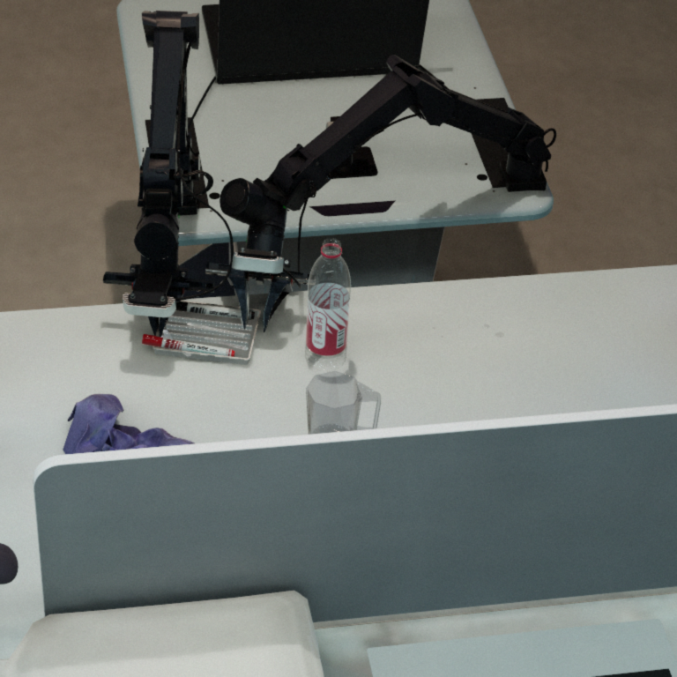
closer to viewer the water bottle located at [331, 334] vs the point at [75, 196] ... The water bottle located at [331, 334]
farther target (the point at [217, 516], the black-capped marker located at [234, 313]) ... The black-capped marker located at [234, 313]
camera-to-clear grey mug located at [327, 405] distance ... 8.9 ft
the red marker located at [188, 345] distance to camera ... 9.2 ft
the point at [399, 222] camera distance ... 10.2 ft
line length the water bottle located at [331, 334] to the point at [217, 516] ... 1.9 ft
